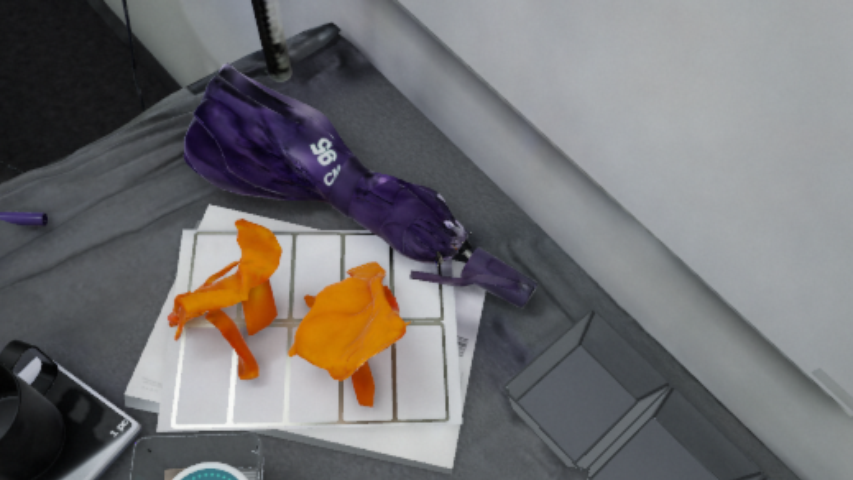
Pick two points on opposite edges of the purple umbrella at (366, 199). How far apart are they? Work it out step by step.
Actual size: about 38.5 cm
Edge pixels: (194, 110), (535, 287)
Apparent size = sqrt((535 - 194)^2 + (287 - 110)^2) = 384 px
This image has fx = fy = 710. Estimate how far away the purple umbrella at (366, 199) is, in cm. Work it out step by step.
Distance = focal length * actual size / apparent size = 710 * 38.5 / 384 = 71.2 cm
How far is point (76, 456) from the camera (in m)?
0.619
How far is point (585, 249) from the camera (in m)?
0.749
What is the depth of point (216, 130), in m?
0.706
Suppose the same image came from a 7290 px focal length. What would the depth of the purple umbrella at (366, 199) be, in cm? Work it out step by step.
Distance = focal length * actual size / apparent size = 7290 * 38.5 / 384 = 730.9 cm
